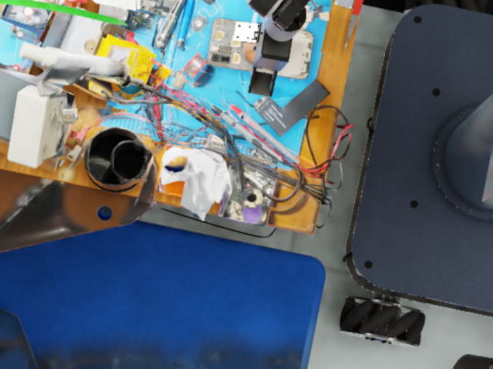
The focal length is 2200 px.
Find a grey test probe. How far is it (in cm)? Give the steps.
Location: (230, 120)
Endpoints: (201, 98), (281, 157)
Apparent span = sqrt((281 - 201)^2 + (157 - 98)^2) = 99 px
Real span: about 14.6 cm
Distance from the camera = focal length * real span / apparent span = 2200 * 14.6 / 99 = 324.4 cm
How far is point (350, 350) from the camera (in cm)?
381.2
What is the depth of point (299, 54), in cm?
325.3
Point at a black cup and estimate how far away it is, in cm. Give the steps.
Location: (104, 155)
Endpoints: (87, 145), (147, 175)
Apparent span = sqrt((147 - 87)^2 + (175 - 145)^2) = 67 px
Real span: about 9.8 cm
Distance from the camera = focal length * real span / apparent span = 2200 * 9.8 / 67 = 321.8 cm
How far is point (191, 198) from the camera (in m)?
3.205
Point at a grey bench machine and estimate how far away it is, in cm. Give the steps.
Location: (6, 100)
Endpoints: (20, 164), (40, 47)
Apparent span = sqrt((40 - 20)^2 + (164 - 47)^2) = 119 px
Real span: about 16.3 cm
Distance from the camera = focal length * real span / apparent span = 2200 * 16.3 / 119 = 301.3 cm
